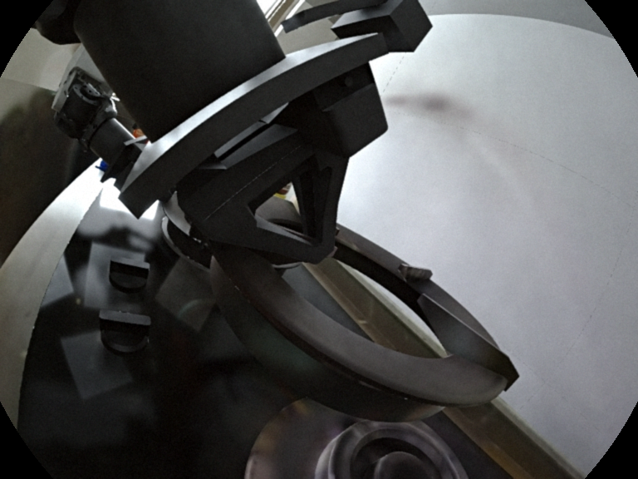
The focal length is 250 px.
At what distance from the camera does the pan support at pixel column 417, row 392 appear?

61 mm.

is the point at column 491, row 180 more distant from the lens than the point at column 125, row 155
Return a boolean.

True

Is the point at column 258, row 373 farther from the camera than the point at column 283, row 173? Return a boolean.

True

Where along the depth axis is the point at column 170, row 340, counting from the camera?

172 mm.

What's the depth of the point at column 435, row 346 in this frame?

340 mm.

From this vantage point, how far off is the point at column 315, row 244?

130 mm.

